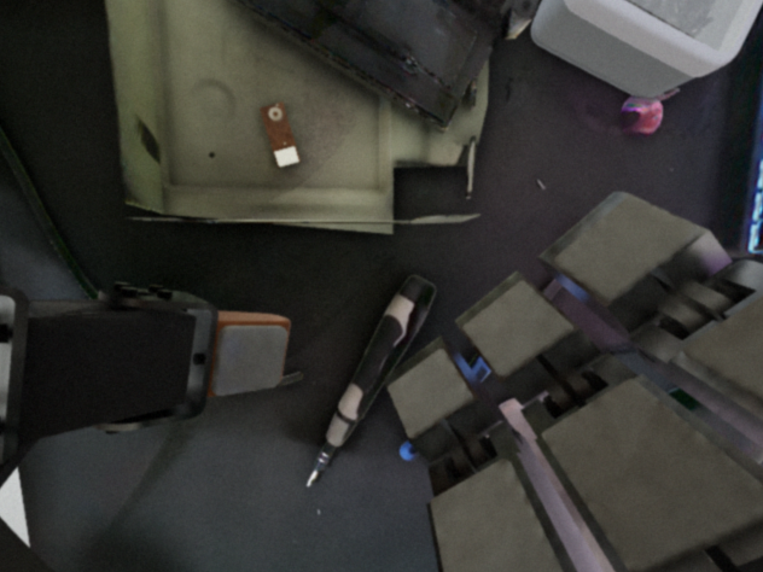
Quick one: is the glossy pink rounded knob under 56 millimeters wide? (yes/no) Yes.
